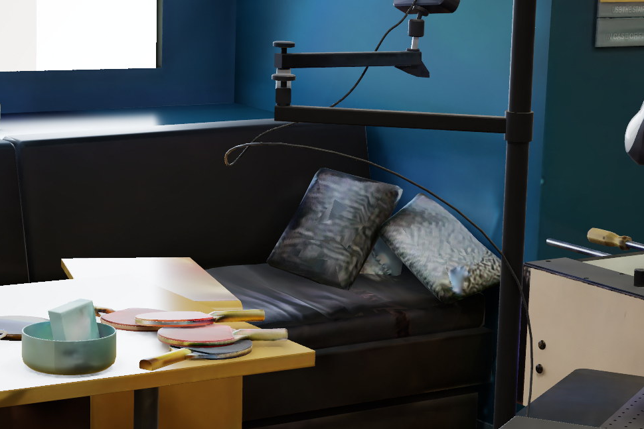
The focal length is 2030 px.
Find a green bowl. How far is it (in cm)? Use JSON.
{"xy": [70, 352], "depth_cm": 351.7}
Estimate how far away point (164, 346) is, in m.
3.778
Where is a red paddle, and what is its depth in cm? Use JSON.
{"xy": [192, 317], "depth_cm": 384.3}
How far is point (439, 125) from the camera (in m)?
3.108
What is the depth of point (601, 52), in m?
5.526
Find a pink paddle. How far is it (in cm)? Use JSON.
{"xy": [208, 339], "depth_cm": 373.0}
